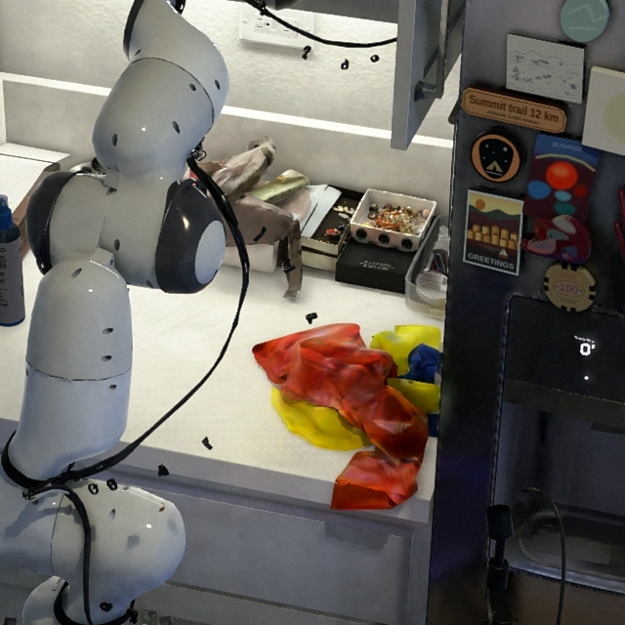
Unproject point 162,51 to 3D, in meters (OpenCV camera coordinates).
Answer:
(-0.159, -0.277, 2.120)

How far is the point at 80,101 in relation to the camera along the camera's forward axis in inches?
121.97

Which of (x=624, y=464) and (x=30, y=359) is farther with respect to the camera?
(x=624, y=464)

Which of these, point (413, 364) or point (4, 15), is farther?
point (4, 15)

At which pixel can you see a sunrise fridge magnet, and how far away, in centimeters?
[571,182], 210.9 centimeters

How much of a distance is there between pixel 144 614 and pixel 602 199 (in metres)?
1.013

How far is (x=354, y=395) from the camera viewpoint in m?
2.628

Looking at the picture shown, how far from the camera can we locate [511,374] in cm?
227.5

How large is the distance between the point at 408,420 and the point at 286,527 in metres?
0.216

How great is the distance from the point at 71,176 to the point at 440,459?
0.578m

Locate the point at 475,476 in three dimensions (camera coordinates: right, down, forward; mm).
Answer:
(192, 194, 2370)

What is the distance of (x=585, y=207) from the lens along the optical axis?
2.120 m

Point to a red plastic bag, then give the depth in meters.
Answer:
(385, 415), 2.596 meters

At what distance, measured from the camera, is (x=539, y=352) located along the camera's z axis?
7.363 feet

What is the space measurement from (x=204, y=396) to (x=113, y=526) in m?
0.606

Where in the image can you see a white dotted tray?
(379,196)

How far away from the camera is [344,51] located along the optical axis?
295.9 centimetres

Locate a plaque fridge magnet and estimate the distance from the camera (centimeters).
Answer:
(478, 99), 209.8 centimeters

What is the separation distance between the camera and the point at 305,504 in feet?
8.640

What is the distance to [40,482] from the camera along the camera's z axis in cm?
209.8

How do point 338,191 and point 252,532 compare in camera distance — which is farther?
point 338,191
